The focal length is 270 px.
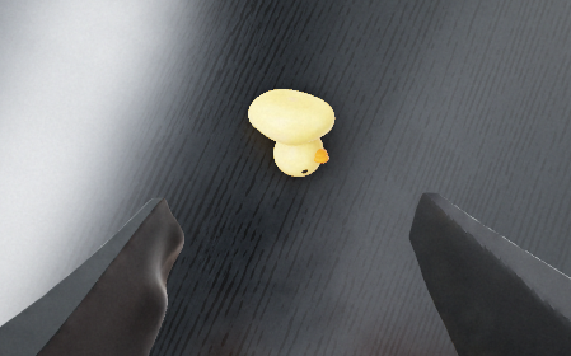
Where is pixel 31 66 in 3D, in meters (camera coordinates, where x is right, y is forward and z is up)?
(-0.147, 0.157, 0.065)

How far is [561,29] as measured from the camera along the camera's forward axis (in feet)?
0.614

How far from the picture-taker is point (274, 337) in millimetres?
167

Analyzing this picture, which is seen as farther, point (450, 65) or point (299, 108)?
point (450, 65)

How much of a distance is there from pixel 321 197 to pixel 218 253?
0.235ft

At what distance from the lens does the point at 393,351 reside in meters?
0.173

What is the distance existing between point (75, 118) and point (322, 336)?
197mm

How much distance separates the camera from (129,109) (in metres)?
0.161

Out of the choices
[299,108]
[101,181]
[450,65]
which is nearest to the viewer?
[299,108]

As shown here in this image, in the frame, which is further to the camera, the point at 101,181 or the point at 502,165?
the point at 502,165

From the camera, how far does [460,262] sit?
0.065 metres

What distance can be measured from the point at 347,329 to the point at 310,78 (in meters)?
0.160

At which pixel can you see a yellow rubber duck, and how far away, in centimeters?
(276, 111), 13.2 centimeters

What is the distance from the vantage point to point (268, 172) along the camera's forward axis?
16.8 centimetres

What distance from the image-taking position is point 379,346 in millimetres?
172

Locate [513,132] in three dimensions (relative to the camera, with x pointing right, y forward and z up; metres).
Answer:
(0.156, 0.183, 0.031)

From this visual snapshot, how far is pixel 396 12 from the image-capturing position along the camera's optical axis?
17.6 cm

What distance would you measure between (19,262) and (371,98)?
230mm
